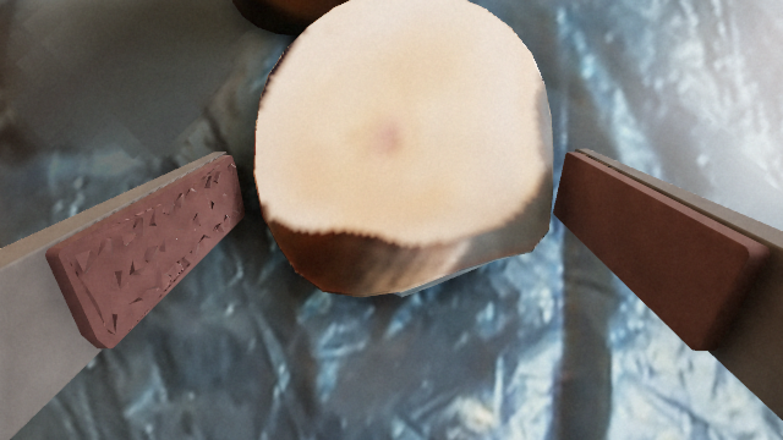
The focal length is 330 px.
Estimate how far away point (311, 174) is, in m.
0.09
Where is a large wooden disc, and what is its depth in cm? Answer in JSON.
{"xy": [378, 119], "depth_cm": 9.3}
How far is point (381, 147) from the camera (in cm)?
9.2
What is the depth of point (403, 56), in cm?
9.6
